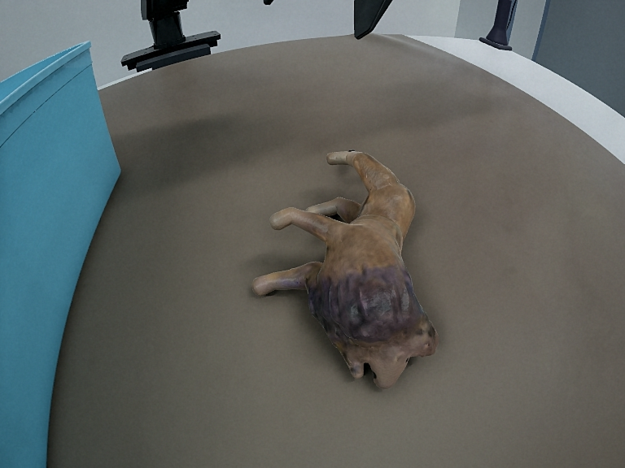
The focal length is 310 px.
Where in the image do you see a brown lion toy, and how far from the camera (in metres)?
(366, 275), 0.101 metres

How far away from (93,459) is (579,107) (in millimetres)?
673

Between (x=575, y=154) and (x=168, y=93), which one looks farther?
(x=168, y=93)

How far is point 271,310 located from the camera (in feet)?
0.433

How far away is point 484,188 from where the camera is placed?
18.9 cm

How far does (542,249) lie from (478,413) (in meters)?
0.112

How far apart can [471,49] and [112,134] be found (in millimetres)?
644

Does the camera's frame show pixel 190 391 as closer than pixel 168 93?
Yes

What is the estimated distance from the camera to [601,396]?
0.089 m

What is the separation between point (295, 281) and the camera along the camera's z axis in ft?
0.424

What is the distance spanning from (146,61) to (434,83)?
1.596 feet

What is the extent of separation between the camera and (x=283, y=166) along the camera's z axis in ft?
0.664

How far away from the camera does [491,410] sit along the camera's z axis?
97 millimetres

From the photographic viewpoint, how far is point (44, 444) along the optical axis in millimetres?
75

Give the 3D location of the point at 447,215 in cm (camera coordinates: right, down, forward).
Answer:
(8.0, -1.1, 17.1)

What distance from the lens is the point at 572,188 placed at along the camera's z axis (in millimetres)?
195

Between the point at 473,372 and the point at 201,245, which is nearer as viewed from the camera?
the point at 473,372

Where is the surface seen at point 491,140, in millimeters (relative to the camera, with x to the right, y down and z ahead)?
(159, -83, 234)
